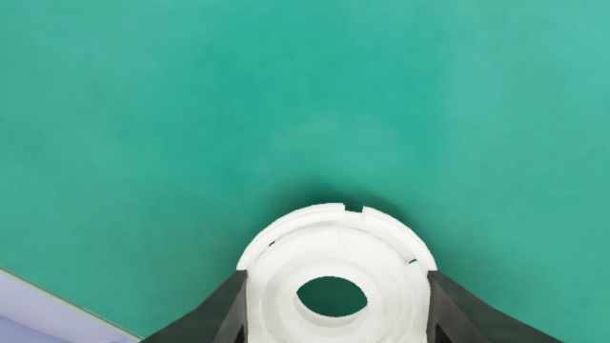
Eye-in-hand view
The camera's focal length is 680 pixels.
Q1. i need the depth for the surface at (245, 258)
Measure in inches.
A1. Somewhere near 6.7 inches.

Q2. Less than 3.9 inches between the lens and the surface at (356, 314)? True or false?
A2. False

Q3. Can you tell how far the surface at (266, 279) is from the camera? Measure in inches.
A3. It's 6.6 inches away.

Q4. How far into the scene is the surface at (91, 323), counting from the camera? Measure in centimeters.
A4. Maybe 109.7 centimeters.

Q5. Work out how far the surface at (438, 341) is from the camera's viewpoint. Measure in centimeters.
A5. 16.3 centimeters or so.

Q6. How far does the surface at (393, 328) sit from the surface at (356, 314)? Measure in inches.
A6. Looks like 0.4 inches.

